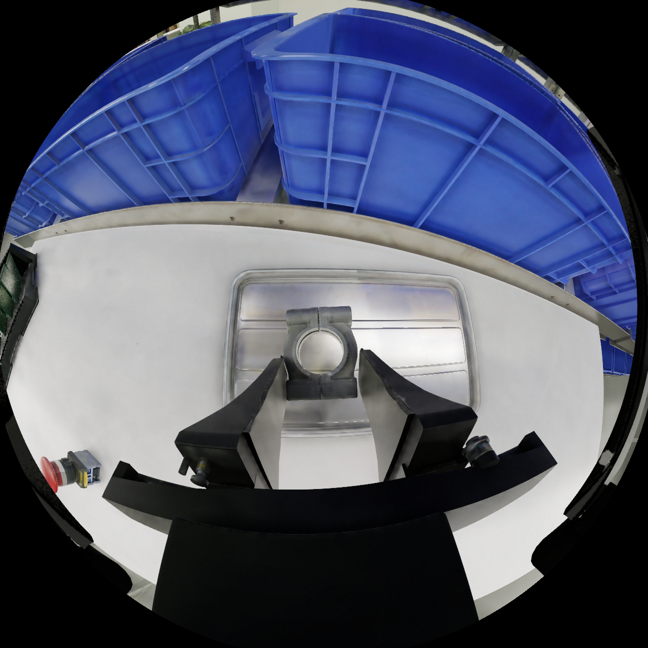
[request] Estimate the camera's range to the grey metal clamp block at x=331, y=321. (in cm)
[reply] roughly 12.6 centimetres
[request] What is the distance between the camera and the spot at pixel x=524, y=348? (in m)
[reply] roughly 0.211 metres
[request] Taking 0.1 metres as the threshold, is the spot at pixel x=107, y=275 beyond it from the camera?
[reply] yes
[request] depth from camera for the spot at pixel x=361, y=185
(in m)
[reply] roughly 0.161 metres
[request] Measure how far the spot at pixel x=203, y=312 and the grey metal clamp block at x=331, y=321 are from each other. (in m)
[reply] roughly 0.142 metres
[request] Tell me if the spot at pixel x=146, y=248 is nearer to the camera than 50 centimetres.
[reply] yes
